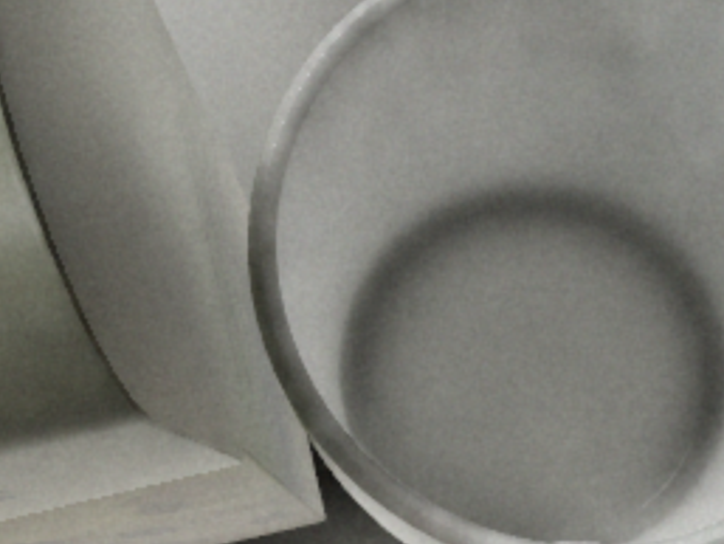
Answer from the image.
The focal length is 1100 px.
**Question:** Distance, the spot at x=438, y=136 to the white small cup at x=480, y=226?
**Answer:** Somewhere around 2.4 cm.

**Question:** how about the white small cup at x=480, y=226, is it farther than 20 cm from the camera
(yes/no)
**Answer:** No.

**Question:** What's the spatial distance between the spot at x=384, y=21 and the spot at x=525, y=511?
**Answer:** It comes to 6.9 cm.

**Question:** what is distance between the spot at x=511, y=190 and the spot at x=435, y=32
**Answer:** Straight line: 4.5 cm.

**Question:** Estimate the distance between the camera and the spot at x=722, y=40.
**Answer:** 10.9 cm, roughly.

